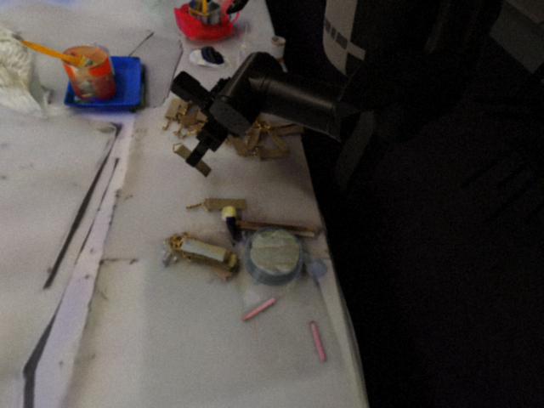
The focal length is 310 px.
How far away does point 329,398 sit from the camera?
616 millimetres

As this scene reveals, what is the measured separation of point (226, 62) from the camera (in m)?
1.310

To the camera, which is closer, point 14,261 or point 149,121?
point 14,261

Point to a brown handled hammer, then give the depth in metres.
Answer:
(304, 232), 0.824 metres

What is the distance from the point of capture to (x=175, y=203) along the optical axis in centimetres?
84.3

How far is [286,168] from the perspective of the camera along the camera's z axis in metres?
0.983

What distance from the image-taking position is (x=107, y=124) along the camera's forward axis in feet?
3.239

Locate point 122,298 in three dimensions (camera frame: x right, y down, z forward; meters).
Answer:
(-0.322, 0.204, 0.674)

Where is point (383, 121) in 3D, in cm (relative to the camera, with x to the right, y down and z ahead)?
(16.8, -12.3, 46.9)

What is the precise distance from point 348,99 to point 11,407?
0.747m

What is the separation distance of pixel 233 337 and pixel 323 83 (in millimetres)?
525

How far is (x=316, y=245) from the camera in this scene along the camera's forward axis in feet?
2.715

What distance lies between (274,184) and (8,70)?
953 millimetres

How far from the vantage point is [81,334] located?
621mm

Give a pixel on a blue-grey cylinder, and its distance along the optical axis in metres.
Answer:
[283, 261], 0.729 metres

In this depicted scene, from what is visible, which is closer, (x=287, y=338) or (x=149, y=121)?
(x=287, y=338)

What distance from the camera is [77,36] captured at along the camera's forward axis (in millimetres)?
1264

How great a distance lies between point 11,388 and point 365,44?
0.990 m

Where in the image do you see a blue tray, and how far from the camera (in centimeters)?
(126, 73), 115.8 centimeters

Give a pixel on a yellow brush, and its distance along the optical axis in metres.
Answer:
[77,59], 0.953 metres

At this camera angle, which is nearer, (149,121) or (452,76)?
(452,76)
